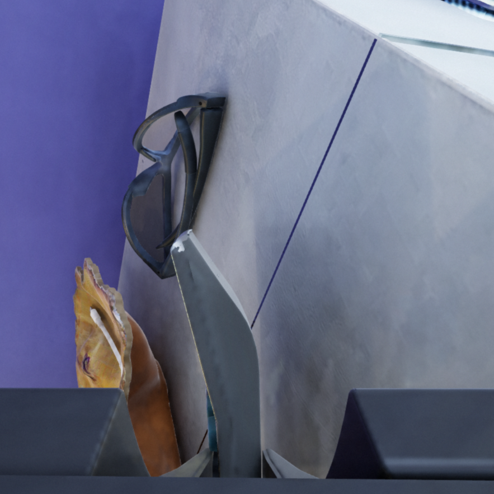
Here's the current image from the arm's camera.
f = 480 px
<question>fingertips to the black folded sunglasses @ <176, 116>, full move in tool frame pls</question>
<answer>0.033 meters to the left; 0.076 meters up; 0.158 meters forward</answer>
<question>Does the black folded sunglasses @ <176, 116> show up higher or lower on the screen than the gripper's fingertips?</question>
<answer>higher</answer>
